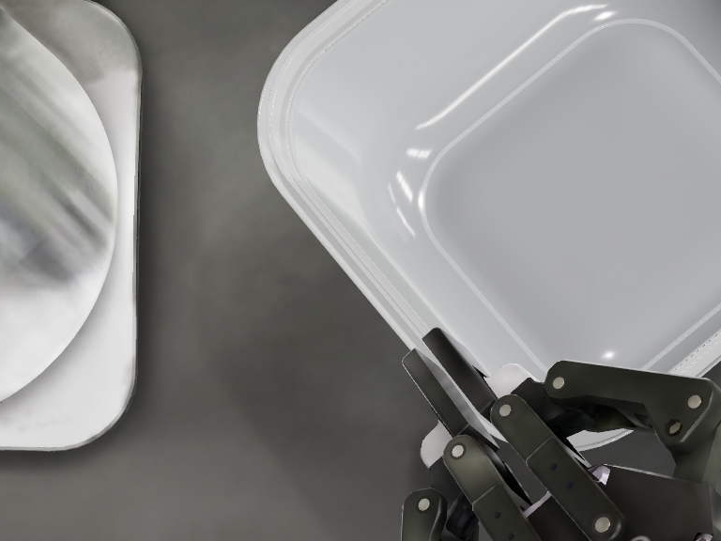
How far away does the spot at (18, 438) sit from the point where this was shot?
1.22 meters.
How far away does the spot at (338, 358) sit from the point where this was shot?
1.23 meters.
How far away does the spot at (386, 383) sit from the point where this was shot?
1.23 meters.
